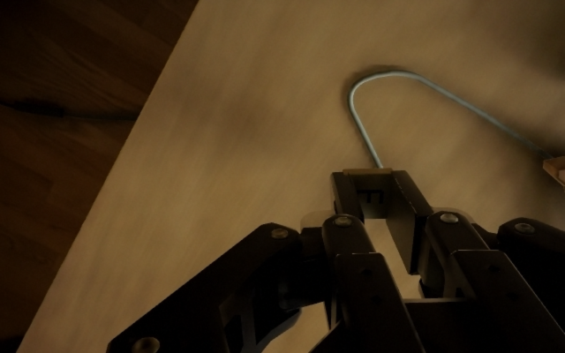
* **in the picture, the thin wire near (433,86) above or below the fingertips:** above
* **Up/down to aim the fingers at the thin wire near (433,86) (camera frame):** up
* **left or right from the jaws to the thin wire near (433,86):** right
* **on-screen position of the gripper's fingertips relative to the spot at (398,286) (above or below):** above
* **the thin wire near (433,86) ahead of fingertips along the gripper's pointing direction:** 1 inch
